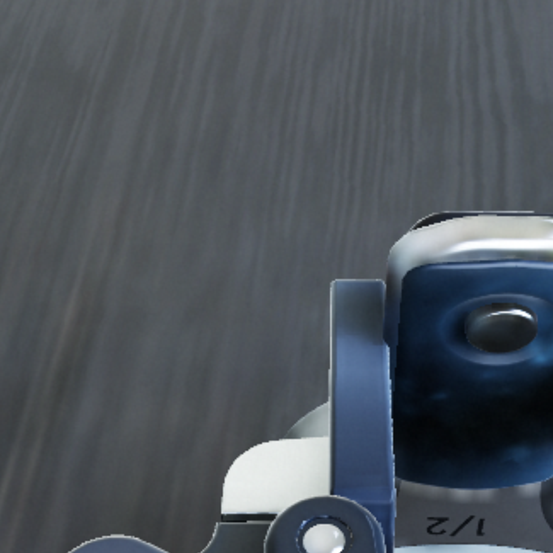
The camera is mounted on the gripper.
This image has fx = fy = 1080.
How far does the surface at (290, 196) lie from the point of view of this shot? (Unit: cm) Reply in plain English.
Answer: 32.7 centimetres from the camera.
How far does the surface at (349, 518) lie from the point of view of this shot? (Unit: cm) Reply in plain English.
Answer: 11.1 centimetres from the camera.
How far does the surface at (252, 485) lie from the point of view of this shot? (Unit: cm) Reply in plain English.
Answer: 12.2 centimetres from the camera.
